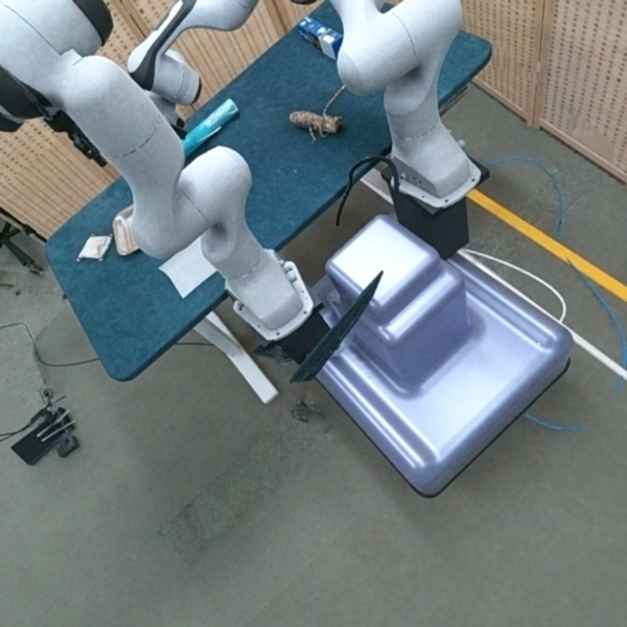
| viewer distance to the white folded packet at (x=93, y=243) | 1.5 meters. |
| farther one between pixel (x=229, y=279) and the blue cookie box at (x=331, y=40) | The blue cookie box at (x=331, y=40). |
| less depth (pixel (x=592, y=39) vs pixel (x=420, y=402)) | Pixel (x=420, y=402). |
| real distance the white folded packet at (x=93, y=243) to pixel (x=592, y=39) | 1.7 meters. |
